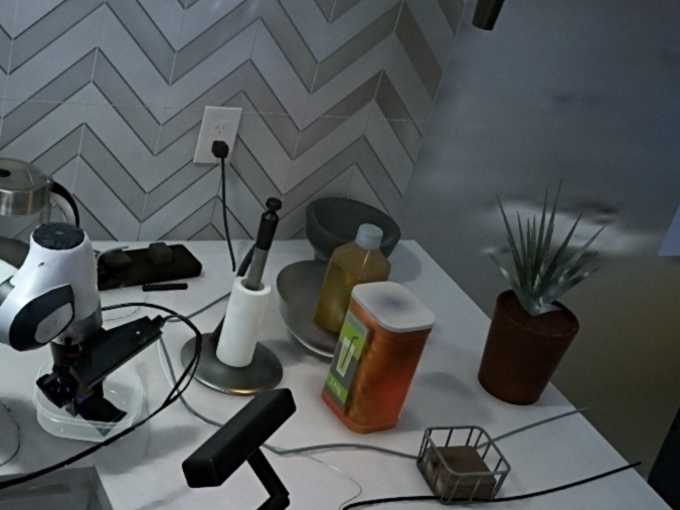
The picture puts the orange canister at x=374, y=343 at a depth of 6 ft.
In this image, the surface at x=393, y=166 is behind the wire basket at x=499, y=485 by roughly 2 ft.
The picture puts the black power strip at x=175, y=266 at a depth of 7 ft.
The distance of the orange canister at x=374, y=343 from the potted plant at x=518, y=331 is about 1 ft.
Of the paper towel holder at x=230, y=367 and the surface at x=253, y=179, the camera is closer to the paper towel holder at x=230, y=367.
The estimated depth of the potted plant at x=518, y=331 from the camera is 7 ft.
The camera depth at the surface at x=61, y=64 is 7 ft.
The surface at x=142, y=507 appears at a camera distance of 5 ft.
